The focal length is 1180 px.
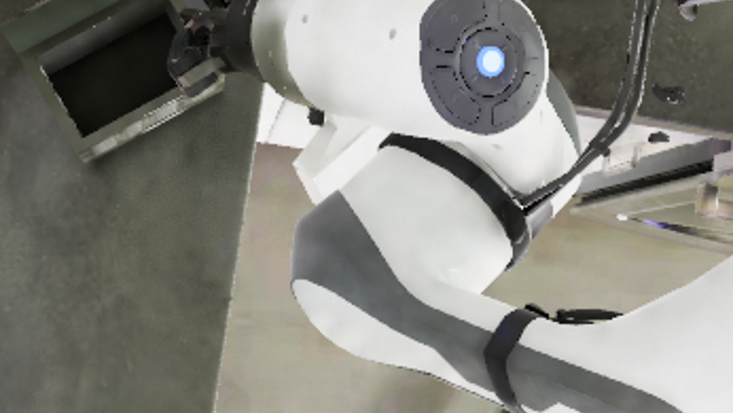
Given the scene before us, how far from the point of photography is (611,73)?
1047 millimetres

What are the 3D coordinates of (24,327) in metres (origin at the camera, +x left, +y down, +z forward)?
(0.277, 0.098, 0.961)

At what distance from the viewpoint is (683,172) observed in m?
1.309

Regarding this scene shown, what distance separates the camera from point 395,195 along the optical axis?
612 mm

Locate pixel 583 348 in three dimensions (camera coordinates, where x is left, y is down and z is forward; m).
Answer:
(-0.096, 0.063, 0.520)

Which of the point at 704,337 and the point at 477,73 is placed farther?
the point at 477,73

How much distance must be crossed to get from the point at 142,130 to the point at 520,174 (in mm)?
444

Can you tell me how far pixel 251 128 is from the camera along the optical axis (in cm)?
99.9

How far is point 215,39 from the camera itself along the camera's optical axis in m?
0.761

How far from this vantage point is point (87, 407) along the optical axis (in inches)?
37.92

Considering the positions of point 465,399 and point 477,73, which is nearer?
point 477,73

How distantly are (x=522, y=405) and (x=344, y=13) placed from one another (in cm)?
21.2

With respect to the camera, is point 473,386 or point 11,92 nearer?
point 473,386

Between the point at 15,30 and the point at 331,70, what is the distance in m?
0.328

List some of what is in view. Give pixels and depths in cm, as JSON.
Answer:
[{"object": "dark box", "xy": [94, 92], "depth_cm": 97.6}]

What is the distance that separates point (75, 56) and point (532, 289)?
110.6 cm

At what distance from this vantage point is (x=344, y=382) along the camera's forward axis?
6.091ft

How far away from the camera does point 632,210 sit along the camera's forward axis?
1.519 meters
